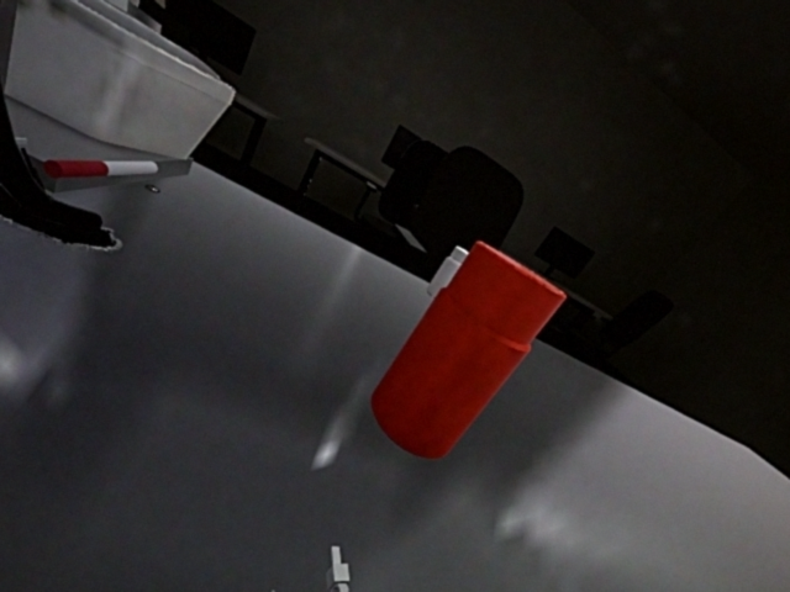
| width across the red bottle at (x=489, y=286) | 0.05 metres |
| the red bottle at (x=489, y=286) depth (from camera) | 0.15 metres |
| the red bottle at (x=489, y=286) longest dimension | 0.11 metres |
